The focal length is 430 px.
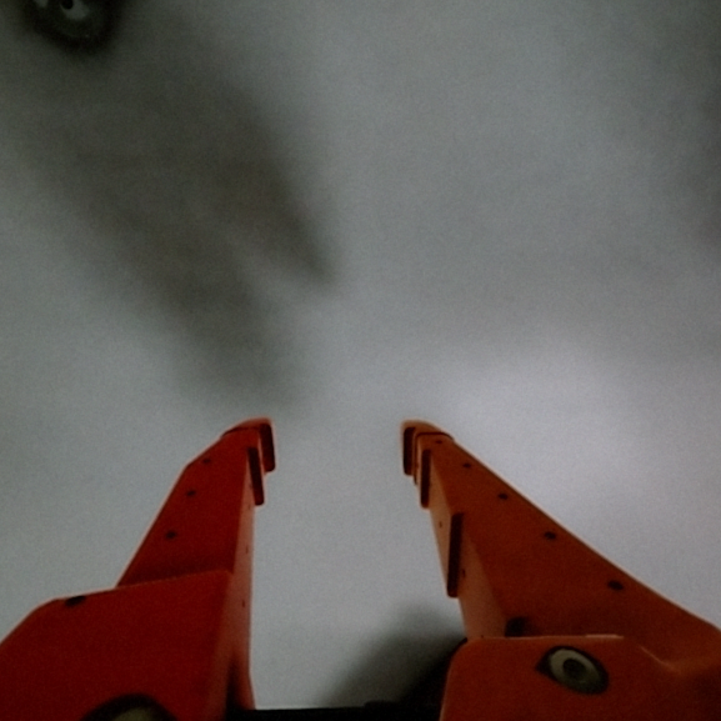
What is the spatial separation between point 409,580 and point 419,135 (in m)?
0.17

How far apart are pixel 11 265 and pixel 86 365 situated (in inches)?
1.48

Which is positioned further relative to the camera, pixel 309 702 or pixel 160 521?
pixel 309 702

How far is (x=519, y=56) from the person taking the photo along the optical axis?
0.374 ft

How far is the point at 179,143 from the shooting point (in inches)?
4.79

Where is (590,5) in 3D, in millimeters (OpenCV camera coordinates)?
(59, -92, 110)

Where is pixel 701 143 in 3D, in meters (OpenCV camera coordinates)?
(0.097, -0.062, 0.121)

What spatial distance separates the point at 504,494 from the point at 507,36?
0.12 meters

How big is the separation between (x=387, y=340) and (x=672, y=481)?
0.399 feet

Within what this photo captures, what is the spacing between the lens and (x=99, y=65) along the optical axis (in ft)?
0.38

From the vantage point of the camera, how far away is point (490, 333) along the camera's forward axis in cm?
14.1

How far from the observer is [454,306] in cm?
13.8

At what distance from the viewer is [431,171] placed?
12.4cm

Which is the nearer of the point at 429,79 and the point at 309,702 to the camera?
the point at 429,79

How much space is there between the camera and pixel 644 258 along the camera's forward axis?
0.13 meters

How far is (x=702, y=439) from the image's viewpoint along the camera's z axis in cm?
15.5

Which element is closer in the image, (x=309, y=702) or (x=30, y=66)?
(x=30, y=66)

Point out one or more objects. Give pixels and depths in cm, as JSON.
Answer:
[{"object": "grey figurine", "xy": [70, 1], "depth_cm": 10.0}]
